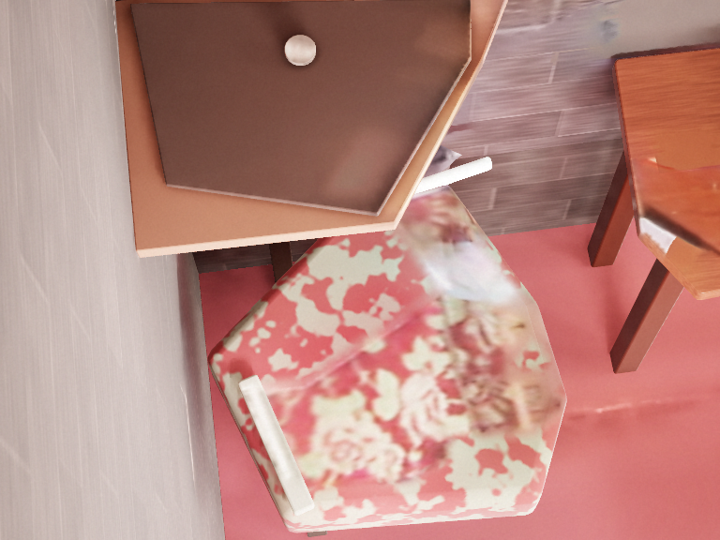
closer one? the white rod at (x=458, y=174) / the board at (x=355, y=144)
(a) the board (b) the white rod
a
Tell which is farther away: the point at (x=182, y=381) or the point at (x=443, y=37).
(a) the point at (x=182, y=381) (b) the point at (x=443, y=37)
a
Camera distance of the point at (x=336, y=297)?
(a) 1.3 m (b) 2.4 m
b
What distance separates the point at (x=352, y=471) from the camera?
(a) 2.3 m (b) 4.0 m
a
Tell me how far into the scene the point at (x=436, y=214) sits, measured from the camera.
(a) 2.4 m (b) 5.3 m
a
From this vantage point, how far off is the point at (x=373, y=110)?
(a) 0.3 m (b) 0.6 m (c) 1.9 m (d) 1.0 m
c
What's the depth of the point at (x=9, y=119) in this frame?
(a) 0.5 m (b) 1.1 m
b
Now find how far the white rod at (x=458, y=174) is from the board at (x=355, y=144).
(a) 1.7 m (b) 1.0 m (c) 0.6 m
c
